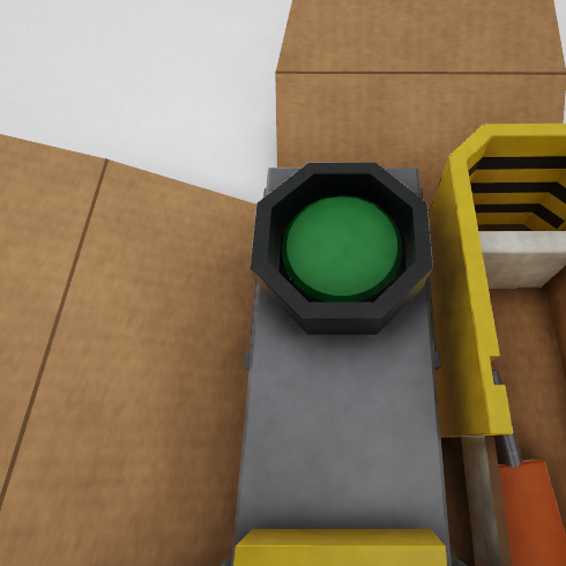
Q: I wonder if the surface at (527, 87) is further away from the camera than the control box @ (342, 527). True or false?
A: true
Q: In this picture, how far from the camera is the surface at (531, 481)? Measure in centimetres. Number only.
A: 10.0
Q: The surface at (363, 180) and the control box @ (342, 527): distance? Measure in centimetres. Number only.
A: 8.5
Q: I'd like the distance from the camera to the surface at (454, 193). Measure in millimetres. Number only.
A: 98
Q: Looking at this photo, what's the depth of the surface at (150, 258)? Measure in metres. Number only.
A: 0.140
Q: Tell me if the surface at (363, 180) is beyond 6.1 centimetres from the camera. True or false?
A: true
